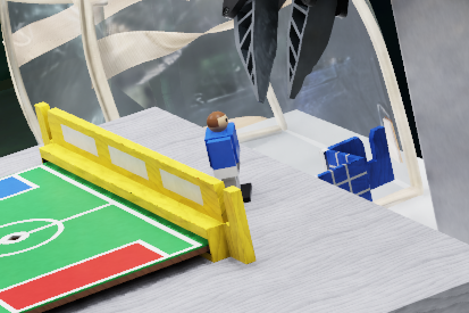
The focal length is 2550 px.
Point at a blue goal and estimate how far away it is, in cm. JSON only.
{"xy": [343, 157], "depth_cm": 174.1}
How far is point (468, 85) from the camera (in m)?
1.45
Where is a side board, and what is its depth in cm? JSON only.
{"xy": [191, 194], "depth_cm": 135.5}
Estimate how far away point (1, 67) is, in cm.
296.7
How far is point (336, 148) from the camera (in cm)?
176.3
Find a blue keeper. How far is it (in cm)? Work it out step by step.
Location: (225, 159)
Opposite edges: (210, 163), (239, 155)
Size in the image = √((239 − 210)² + (163 − 155)²) = 30 px
Physical size ≈ 1.7 cm
Distance from the camera = focal length × physical size / size in the image = 2550 × 1.7 / 30 = 144.5 cm
